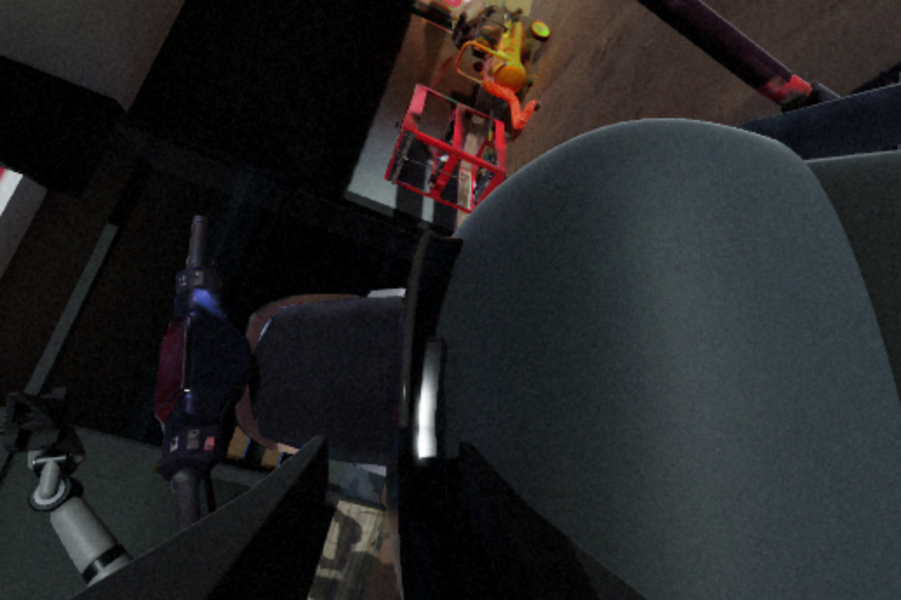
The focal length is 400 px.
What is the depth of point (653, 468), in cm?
9.5
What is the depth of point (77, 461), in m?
0.74
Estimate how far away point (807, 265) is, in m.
0.10
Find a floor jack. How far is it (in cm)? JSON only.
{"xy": [802, 94], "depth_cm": 63.8}
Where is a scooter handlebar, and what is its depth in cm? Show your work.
Pixel: (213, 350)
Endpoints: (158, 372), (248, 381)
Apparent span = √((248 - 158)² + (381 - 372)²) = 90 px
True span ≈ 16.5 cm
Distance = focal length × true span / apparent span = 400 × 16.5 / 90 = 73.3 cm
